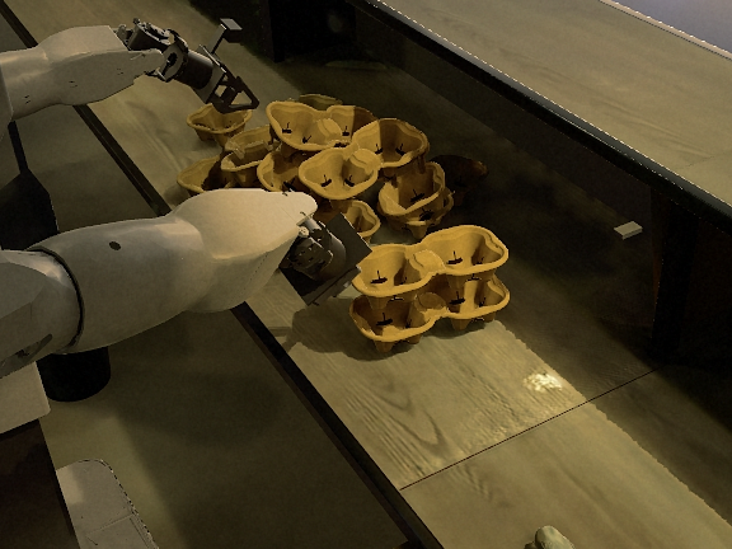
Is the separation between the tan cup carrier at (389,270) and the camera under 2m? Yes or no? yes
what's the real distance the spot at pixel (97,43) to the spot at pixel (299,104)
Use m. 0.33m
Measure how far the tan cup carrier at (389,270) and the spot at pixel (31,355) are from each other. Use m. 0.62m
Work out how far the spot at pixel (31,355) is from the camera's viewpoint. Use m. 0.84m
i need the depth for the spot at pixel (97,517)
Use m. 1.86m
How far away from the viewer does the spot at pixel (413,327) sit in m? 1.38m
